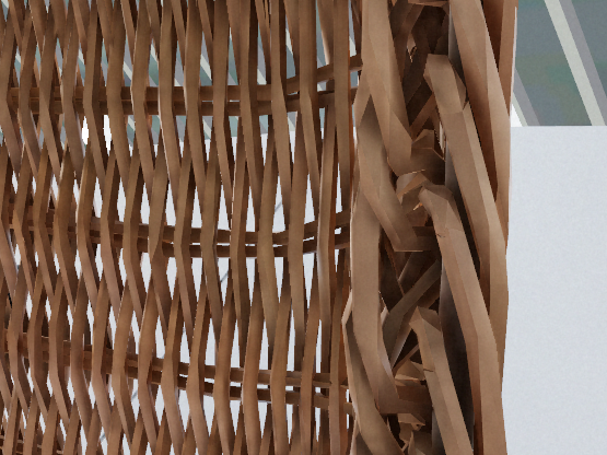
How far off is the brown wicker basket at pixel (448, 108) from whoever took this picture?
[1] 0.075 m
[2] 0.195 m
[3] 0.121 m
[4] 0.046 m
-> 1
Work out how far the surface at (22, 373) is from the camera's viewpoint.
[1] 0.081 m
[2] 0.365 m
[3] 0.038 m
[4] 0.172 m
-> 4
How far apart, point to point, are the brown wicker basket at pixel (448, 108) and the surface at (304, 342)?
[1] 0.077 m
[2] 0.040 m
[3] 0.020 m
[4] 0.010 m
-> 1
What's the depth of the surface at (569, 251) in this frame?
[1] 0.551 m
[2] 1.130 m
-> 1
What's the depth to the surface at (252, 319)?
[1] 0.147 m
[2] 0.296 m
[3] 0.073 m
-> 1
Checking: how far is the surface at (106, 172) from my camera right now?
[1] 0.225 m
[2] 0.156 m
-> 2
